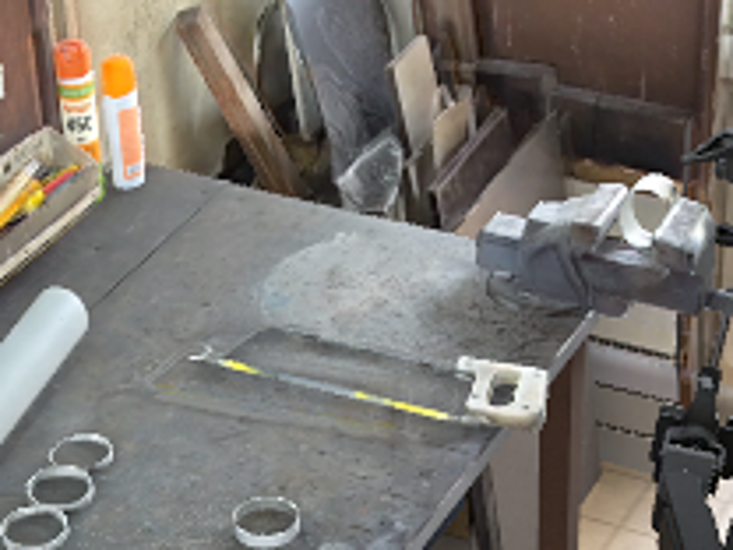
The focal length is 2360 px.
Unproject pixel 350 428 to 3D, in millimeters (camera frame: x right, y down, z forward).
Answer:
(-19, 182, 2804)

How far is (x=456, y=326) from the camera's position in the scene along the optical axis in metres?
2.991

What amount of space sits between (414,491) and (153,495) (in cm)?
30.0

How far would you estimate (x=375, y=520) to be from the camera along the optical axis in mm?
2648

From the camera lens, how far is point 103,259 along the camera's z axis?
316.0cm

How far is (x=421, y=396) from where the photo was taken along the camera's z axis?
2.858 metres

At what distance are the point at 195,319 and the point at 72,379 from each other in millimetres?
197

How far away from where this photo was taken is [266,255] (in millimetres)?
3155

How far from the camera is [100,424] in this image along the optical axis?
2824 millimetres

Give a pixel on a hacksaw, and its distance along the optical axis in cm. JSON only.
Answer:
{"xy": [530, 379], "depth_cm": 283.8}

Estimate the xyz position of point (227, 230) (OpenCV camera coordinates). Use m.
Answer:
(-0.190, -0.060, 3.215)

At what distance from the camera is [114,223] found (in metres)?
3.241

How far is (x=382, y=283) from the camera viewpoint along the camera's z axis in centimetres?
308.5

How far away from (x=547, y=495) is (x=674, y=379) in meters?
0.937
